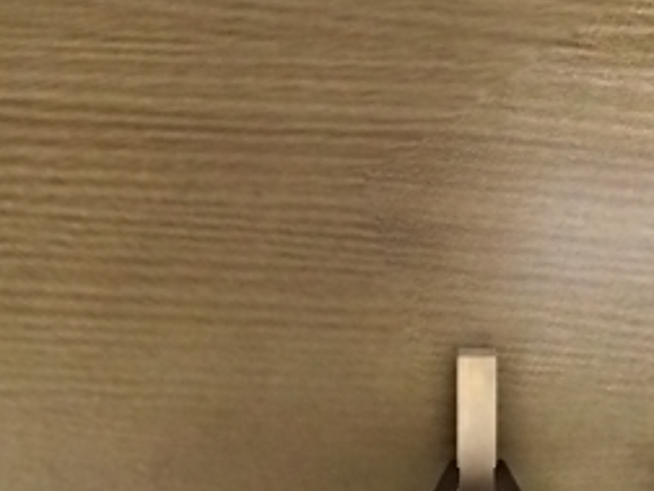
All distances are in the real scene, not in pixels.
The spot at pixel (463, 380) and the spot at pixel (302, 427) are 0.047m apart.
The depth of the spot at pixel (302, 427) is 0.214m.
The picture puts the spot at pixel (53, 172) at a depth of 0.219m.
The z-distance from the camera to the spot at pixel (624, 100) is 0.190m.
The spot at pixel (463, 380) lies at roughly 0.195m from the camera.
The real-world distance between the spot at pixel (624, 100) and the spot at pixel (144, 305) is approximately 0.135m.
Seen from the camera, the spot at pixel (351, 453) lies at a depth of 0.213m.
